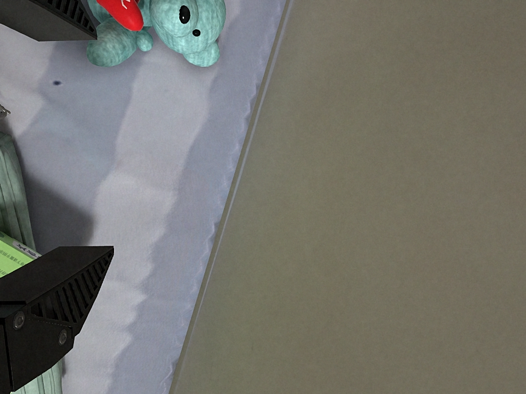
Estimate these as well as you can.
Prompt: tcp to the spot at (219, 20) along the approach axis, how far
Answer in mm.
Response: 97 mm

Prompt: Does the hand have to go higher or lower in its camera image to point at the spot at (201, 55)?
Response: up

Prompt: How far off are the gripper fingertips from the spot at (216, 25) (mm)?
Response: 140 mm

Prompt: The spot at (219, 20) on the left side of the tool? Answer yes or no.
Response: no

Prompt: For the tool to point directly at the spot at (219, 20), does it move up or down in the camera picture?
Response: up

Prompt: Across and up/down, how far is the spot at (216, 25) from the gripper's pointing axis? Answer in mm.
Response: right by 50 mm / up by 87 mm

